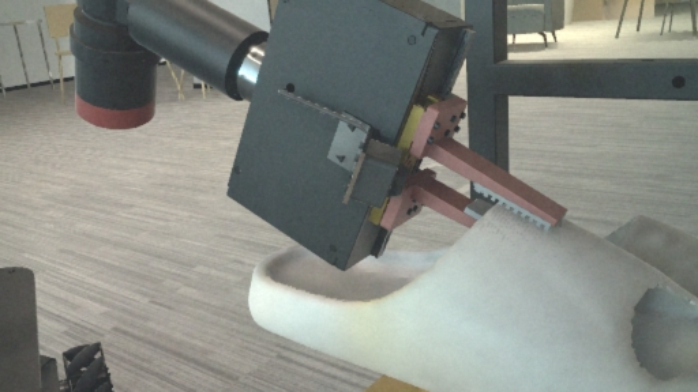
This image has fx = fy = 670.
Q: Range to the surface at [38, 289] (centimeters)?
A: 188.4
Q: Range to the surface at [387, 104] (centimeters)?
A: 32.1
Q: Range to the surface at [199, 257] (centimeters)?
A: 200.1
